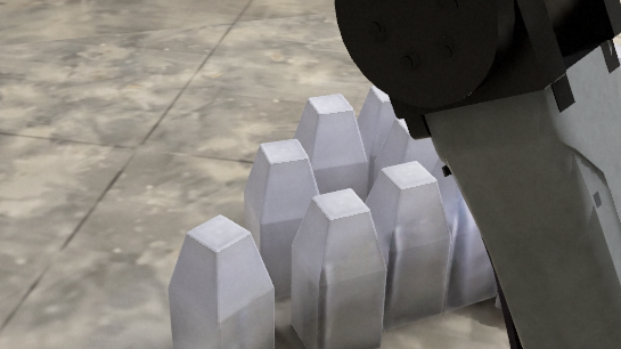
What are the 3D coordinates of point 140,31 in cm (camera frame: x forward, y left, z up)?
(116.2, 22.6, 19.0)

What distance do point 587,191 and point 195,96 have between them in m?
0.742

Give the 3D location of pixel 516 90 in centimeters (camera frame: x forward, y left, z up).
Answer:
(28.4, -6.7, 2.7)

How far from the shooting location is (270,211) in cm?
65.6

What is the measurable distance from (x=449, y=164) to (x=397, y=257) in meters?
0.319

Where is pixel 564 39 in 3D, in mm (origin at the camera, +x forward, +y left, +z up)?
(325, -94, 50)

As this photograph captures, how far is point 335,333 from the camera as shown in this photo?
62.4 centimetres

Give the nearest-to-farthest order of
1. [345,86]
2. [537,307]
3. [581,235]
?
[581,235], [537,307], [345,86]

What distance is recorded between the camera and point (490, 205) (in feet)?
1.053

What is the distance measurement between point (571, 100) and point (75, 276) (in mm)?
519

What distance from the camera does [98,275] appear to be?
28.31 inches

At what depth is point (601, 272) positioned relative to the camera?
306 millimetres

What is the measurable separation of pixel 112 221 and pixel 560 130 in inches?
22.13

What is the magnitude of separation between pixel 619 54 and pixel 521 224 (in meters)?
0.566

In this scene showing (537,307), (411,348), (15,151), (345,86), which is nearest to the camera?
(537,307)

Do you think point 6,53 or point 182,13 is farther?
point 182,13

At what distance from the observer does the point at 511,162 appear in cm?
30.3

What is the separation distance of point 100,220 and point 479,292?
33.8 cm

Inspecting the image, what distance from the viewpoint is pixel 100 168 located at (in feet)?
2.830

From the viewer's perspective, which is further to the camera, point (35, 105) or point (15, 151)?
point (35, 105)

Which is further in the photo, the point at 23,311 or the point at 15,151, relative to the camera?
the point at 15,151

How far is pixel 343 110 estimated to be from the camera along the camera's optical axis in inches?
28.29

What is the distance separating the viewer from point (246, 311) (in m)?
0.581
